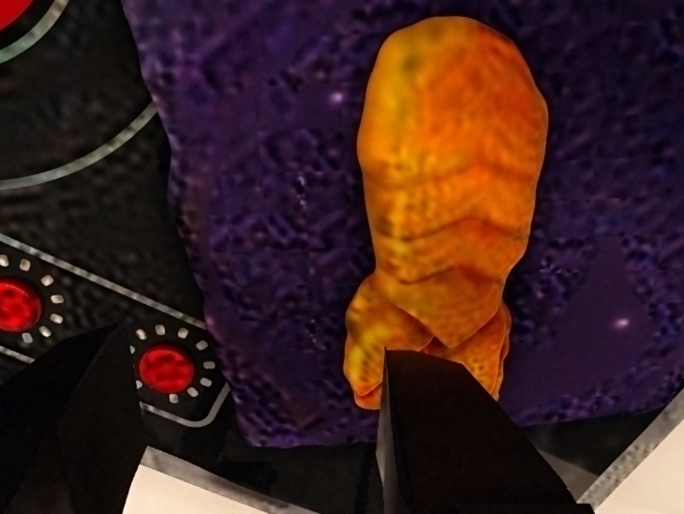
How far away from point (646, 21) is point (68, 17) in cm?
10.1

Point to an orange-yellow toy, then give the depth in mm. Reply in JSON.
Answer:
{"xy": [465, 104], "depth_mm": 89}

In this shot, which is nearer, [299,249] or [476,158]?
[476,158]

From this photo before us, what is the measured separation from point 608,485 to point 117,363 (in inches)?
5.26

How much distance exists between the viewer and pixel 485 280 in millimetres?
102

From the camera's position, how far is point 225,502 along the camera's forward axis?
0.533ft

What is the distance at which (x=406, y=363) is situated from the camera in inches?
3.15

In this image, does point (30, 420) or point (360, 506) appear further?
point (360, 506)

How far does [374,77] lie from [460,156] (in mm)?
20

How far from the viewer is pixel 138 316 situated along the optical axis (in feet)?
0.44

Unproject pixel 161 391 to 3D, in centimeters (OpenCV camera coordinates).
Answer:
(-4.2, 3.2, 13.9)

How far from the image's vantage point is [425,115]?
0.09m

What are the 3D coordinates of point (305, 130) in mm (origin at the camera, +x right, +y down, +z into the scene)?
(-6, -22, 105)

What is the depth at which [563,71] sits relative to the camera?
0.331ft

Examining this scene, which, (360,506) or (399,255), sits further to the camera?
(360,506)

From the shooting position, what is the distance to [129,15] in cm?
9.8

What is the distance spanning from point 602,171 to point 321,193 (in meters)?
0.05

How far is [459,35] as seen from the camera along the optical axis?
0.09 m
